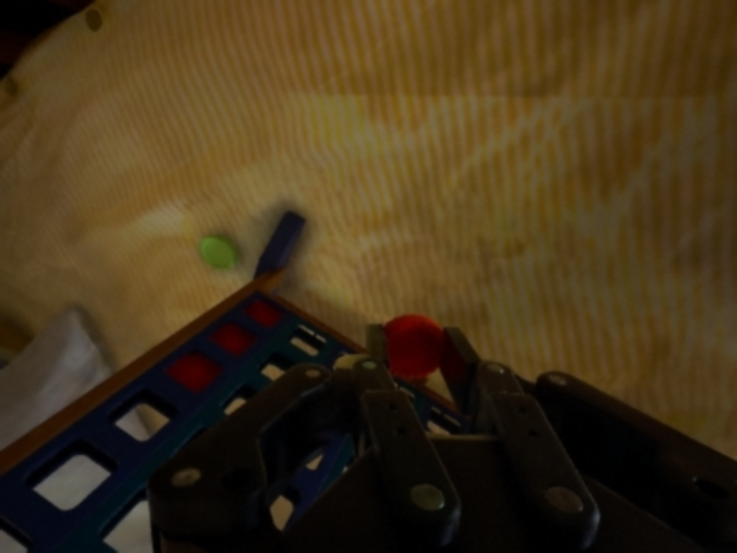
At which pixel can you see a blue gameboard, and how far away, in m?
(100, 431), 0.155 m

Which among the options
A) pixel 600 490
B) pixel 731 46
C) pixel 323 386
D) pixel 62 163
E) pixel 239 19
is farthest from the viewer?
pixel 62 163

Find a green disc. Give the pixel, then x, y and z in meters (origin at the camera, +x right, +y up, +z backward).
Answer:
(229, 257), at (-0.115, 0.016, -0.305)

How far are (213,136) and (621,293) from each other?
11.23 inches

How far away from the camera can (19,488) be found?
0.131m

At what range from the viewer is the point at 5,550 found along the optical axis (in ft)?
1.183

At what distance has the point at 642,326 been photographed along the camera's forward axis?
0.217 m

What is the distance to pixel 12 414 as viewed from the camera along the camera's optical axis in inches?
14.53

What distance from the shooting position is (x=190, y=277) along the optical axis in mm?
336

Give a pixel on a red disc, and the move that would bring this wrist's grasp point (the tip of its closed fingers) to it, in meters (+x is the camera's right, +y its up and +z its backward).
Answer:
(418, 346), offset (0.003, 0.001, 0.003)

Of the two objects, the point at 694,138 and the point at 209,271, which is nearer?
the point at 694,138

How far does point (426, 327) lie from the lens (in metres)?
0.163

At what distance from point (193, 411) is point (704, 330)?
0.851 ft

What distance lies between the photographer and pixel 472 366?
0.437 feet

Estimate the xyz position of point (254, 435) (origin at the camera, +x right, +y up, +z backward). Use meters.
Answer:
(-0.027, -0.038, -0.087)

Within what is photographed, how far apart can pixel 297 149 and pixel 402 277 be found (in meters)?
0.117

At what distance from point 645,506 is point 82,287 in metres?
0.458

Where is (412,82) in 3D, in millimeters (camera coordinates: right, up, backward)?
(25, 111, -213)

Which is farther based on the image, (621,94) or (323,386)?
(621,94)

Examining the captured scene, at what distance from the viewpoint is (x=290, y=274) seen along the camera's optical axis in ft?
1.017
